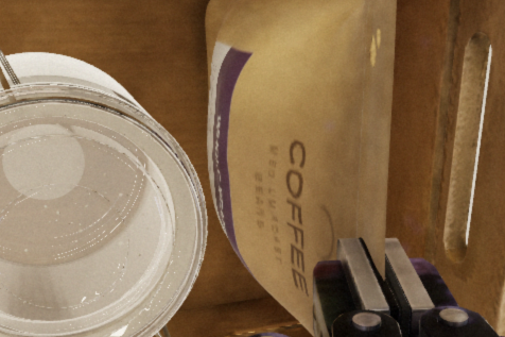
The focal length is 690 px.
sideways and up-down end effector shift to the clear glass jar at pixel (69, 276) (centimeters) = left: 8.4; down: 2.2
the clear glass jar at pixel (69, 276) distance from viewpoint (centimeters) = 21.7
